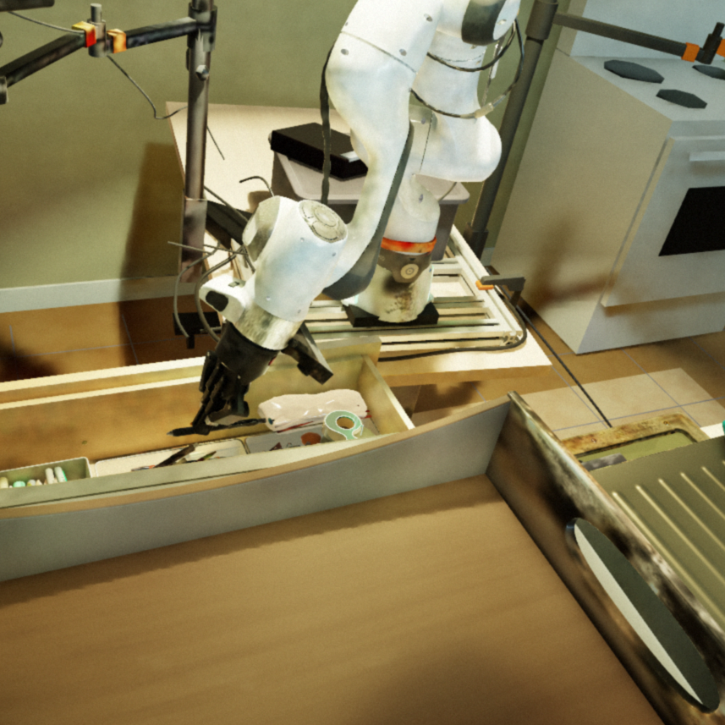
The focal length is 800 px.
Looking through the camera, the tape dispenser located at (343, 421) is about 132.9 cm away.
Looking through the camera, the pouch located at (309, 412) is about 132.6 cm away.
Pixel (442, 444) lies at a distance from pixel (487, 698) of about 19.1 cm.
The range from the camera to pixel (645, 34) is 160.5 cm.
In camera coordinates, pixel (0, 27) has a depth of 214.5 cm.
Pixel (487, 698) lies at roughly 49.7 cm from the camera.
